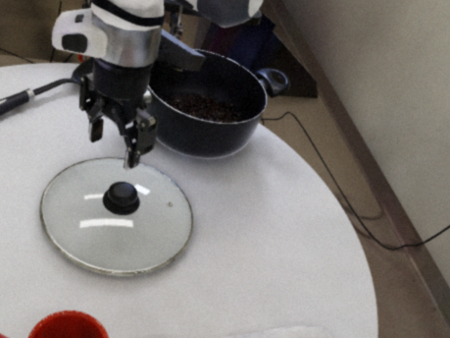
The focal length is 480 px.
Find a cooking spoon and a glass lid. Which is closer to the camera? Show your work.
Cooking spoon: at (15, 102), depth ≈ 87.7 cm
Glass lid: at (120, 215), depth ≈ 74.1 cm
Comparison: 74.1 < 87.7
Closer to the camera: glass lid
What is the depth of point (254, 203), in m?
0.88
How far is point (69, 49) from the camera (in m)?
0.57
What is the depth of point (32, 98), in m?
0.90
